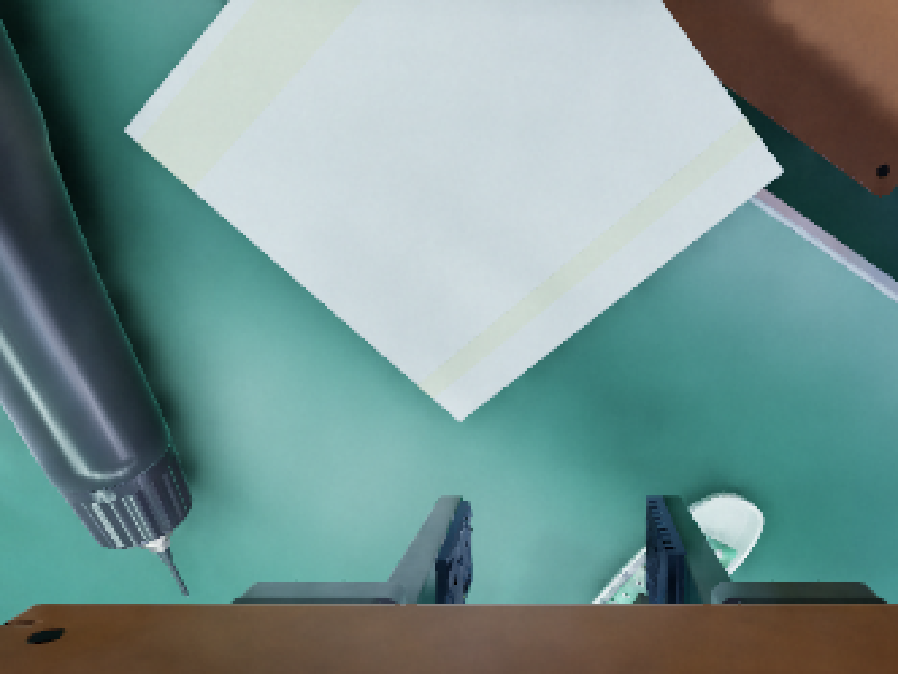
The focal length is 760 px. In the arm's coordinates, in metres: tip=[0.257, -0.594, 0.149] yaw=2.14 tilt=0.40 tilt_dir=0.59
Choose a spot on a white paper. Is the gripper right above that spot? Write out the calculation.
White paper: at (450, 150)
Spot straight below the gripper: (559, 409)
Gap right in the picture ≈ -0.029 m
Gap up in the picture ≈ 0.085 m
Picture right, in the arm's axes = (cos(yaw), sin(yaw)) = (cos(2.14), sin(2.14)) = (-0.539, 0.842)
Picture up, in the arm's axes = (-sin(yaw), cos(yaw)) = (-0.842, -0.539)
Move = gap right * picture right + gap up * picture up = -0.029 * (-0.539, 0.842) + 0.085 * (-0.842, -0.539) = (-0.056, -0.070) m
Target = tip + move = (0.257, -0.594) + (-0.056, -0.070) = (0.201, -0.664) m
Distance to move = sqrt((-0.056)^2 + (-0.070)^2) = 0.090 m
Lined up (within 0.02 m)? 0.090 >= 0.02, so no
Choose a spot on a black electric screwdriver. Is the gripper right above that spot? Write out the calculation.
Black electric screwdriver: at (87, 426)
Spot straight below the gripper: (559, 409)
Gap right in the picture ≈ -0.132 m
Gap up in the picture ≈ 0.017 m (measured parallel to the ground, though from here the point appears below the landing spot)
Picture right, in the arm's axes = (cos(yaw), sin(yaw)) = (cos(2.14), sin(2.14)) = (-0.539, 0.842)
Picture up, in the arm's axes = (-sin(yaw), cos(yaw)) = (-0.842, -0.539)
Move = gap right * picture right + gap up * picture up = -0.132 * (-0.539, 0.842) + 0.017 * (-0.842, -0.539) = (0.057, -0.120) m
Target = tip + move = (0.257, -0.594) + (0.057, -0.120) = (0.314, -0.714) m
Distance to move = sqrt(0.057^2 + (-0.120)^2) = 0.133 m
Lined up (within 0.02 m)? 0.133 >= 0.02, so no
